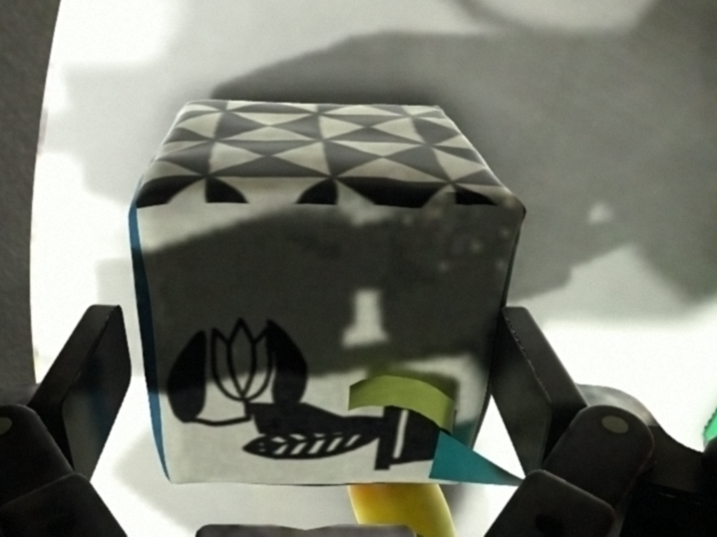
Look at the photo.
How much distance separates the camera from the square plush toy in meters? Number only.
0.122
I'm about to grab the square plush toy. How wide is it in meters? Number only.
0.079
